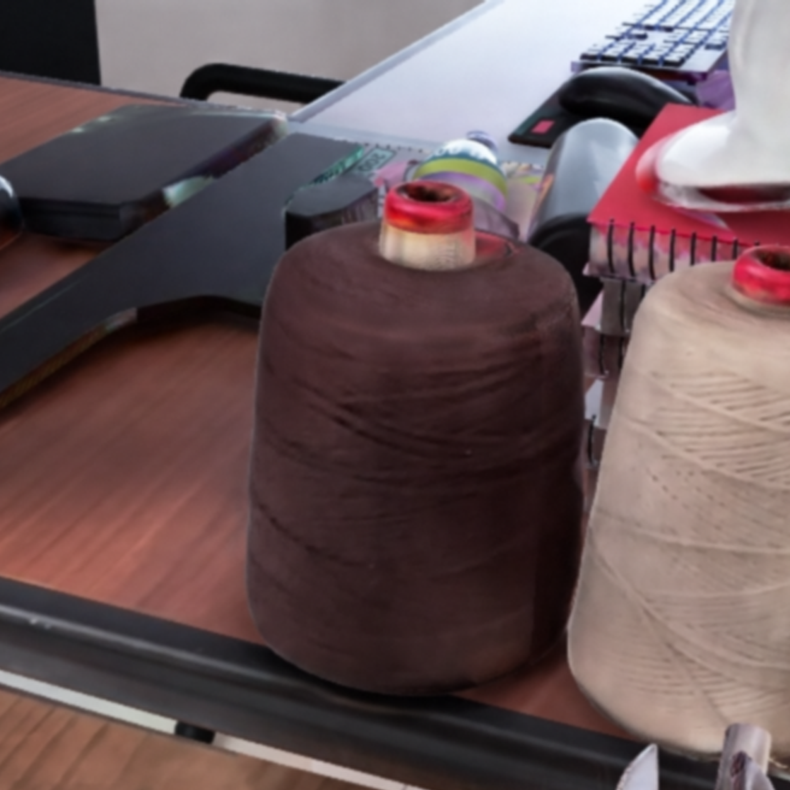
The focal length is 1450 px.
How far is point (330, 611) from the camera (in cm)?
53.7
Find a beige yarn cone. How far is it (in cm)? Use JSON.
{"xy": [748, 404], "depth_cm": 45.9}
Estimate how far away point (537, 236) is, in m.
0.820
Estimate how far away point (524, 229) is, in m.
0.969
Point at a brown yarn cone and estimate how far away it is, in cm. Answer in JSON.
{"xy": [392, 344], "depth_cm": 48.5}
